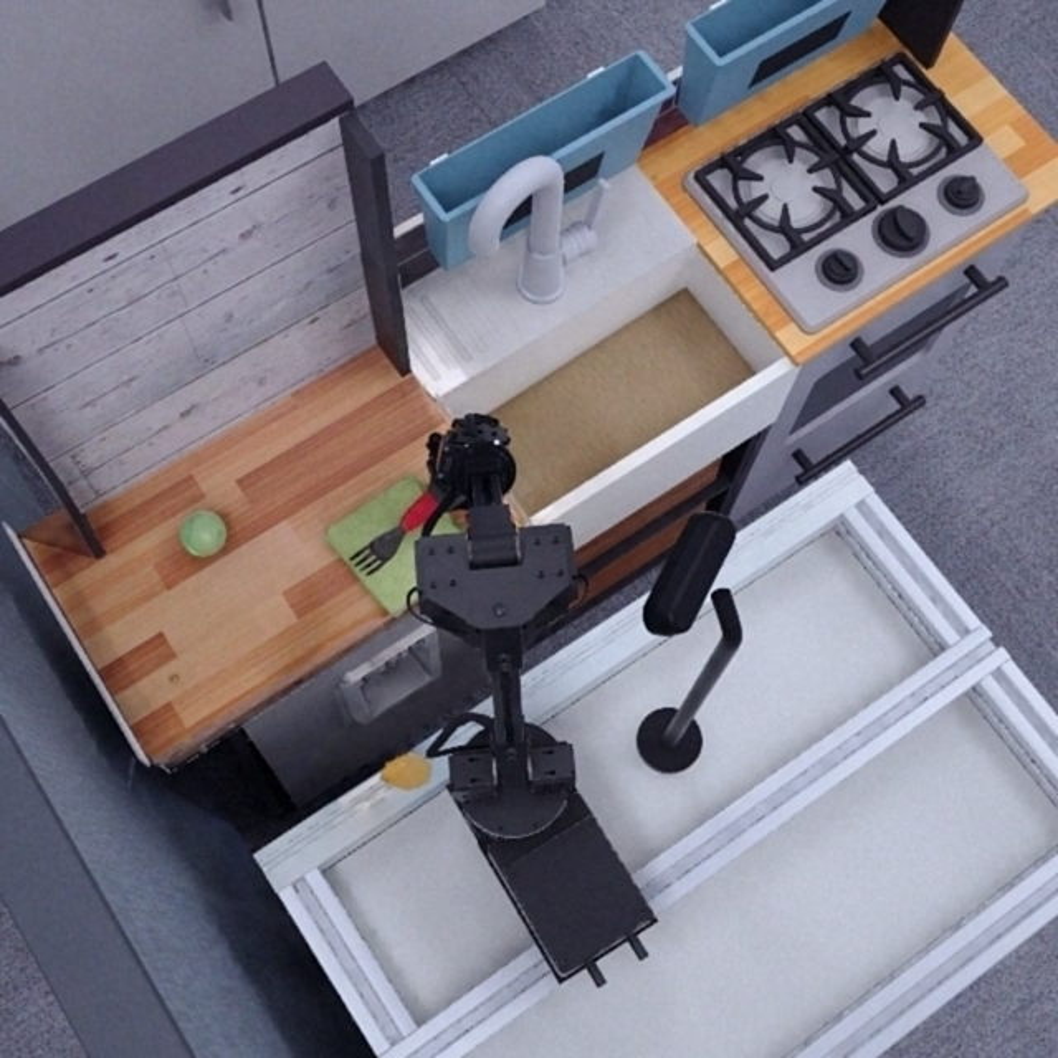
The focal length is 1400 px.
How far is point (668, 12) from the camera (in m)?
2.166
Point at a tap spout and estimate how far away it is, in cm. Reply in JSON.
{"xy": [536, 179], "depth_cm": 117.9}
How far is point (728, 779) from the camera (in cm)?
127.5
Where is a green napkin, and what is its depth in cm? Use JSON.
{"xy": [400, 577], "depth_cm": 127.5}
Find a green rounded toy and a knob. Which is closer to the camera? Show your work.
Green rounded toy: at (202, 529), depth: about 125.2 cm
Knob: at (893, 228), depth: about 140.0 cm
Depths: 125.2 < 140.0
Answer: green rounded toy
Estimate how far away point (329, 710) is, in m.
1.413
